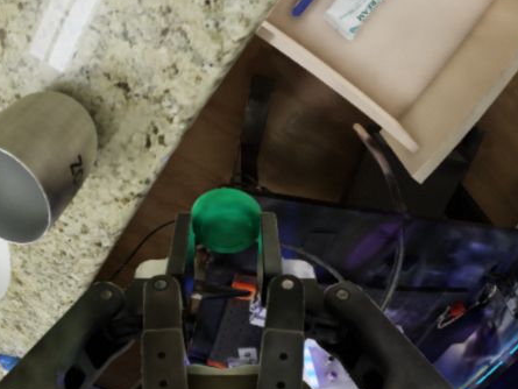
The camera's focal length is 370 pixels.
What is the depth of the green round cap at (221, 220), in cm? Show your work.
Physical size ≈ 2.9 cm
Opposite edges: (192, 220), (259, 220)
Size in pixels = 259 − 192 = 67 px
Depth = focal length × physical size / size in pixels = 370 × 2.9 / 67 = 16.0 cm
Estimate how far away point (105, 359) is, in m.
0.113
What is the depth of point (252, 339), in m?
0.615
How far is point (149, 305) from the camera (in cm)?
11.0
